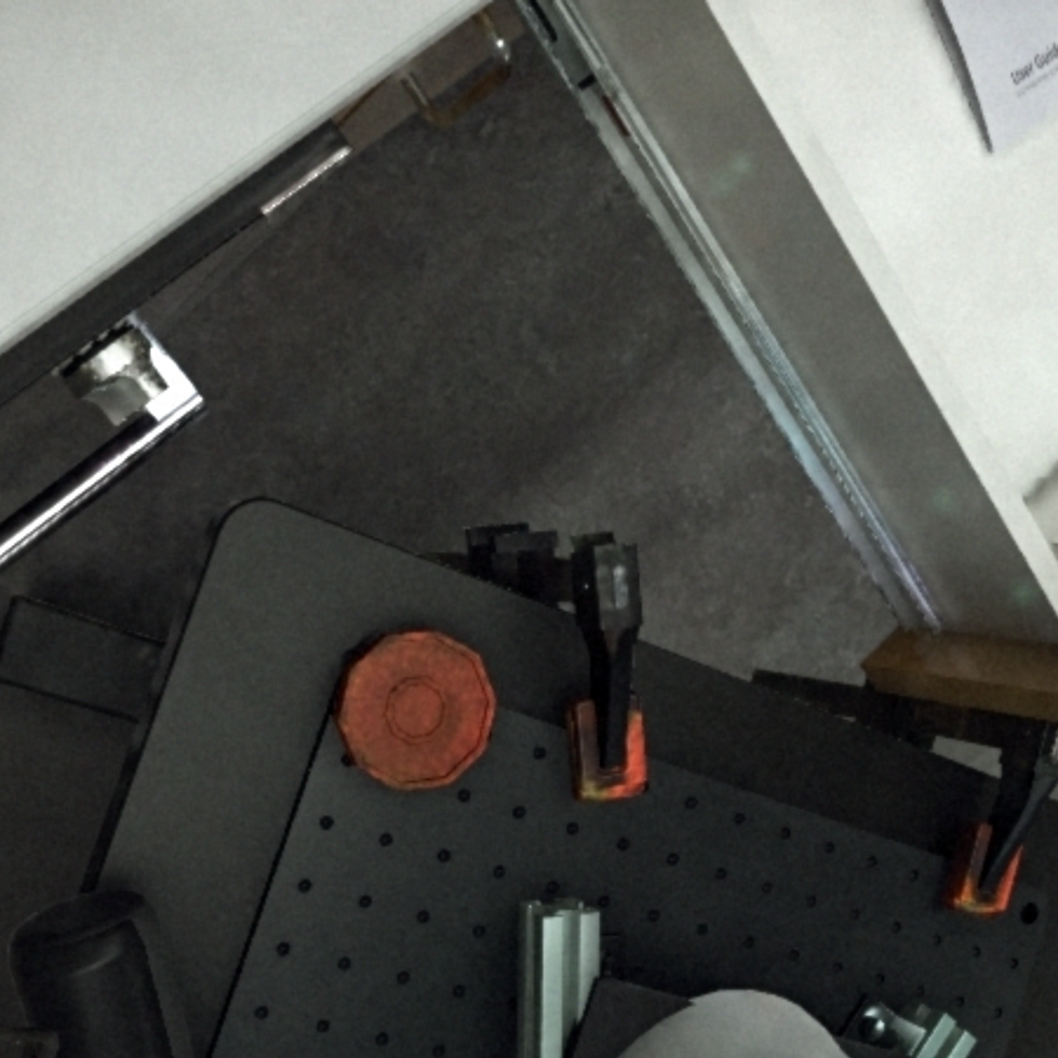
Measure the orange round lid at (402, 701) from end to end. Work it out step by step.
True size ≈ 6.5 cm
Edge pixels: (345, 667), (483, 750)
Size in the image = sqrt((483 - 345)^2 + (750 - 667)^2) = 161 px
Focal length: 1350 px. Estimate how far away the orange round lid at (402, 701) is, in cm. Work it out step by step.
Depth = focal length * true size / size in the image = 1350 * 6.5 / 161 = 54.5 cm
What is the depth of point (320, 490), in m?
1.265
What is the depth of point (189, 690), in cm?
50.1
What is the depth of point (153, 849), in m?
0.501
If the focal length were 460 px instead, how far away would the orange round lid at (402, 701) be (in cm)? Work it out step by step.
Depth = focal length * true size / size in the image = 460 * 6.5 / 161 = 18.6 cm
